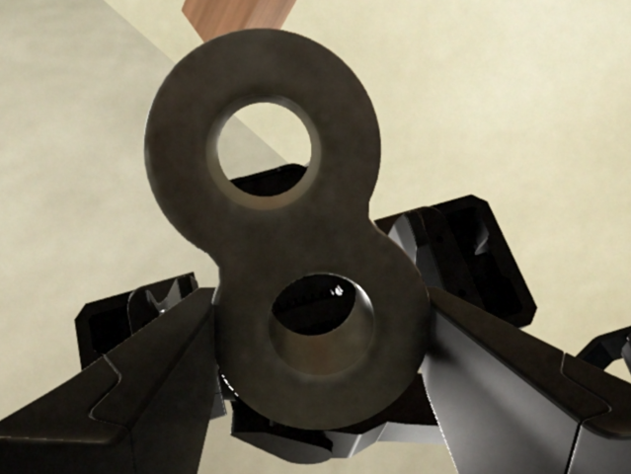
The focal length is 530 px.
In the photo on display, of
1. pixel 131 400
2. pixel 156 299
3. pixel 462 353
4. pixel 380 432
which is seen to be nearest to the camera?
pixel 131 400

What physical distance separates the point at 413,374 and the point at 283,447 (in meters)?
0.266

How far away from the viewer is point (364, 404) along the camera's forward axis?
0.100 meters

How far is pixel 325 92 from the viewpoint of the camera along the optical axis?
89 millimetres

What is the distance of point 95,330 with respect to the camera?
8.75 inches

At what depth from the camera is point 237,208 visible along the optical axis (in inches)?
3.62

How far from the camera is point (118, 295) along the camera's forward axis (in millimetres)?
221

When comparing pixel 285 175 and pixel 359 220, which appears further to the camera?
pixel 285 175

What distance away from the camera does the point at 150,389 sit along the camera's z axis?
6.4cm

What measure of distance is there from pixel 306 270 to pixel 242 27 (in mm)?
1558

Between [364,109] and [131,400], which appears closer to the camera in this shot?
[131,400]

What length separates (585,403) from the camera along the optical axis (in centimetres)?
6.3

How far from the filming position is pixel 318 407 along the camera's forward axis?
0.327ft

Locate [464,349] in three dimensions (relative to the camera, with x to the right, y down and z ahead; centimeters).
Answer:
(2.4, 1.8, 8.6)

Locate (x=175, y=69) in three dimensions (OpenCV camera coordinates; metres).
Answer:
(-0.023, -0.028, 0.087)

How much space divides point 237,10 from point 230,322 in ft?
5.179

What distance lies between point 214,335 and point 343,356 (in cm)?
2.7
